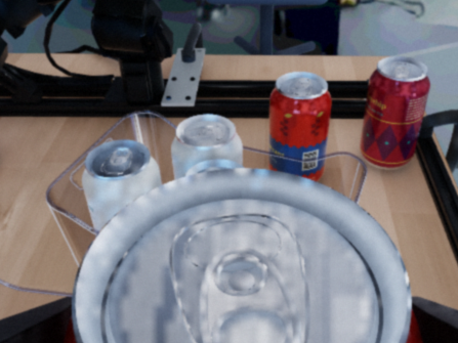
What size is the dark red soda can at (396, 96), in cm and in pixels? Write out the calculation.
Actual size ≈ 13.0 cm
Opposite edges: (380, 168), (405, 57)
Size in the image = √((405 - 380)² + (168 - 57)²) = 114 px
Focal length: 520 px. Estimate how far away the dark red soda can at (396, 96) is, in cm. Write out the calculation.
Distance from the camera = focal length × actual size / size in the image = 520 × 13.0 / 114 = 59.3 cm
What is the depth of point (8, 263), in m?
0.511
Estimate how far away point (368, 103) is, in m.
0.585
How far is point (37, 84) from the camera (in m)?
0.756
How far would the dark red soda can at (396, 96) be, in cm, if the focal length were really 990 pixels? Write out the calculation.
Distance from the camera = focal length × actual size / size in the image = 990 × 13.0 / 114 = 112.9 cm
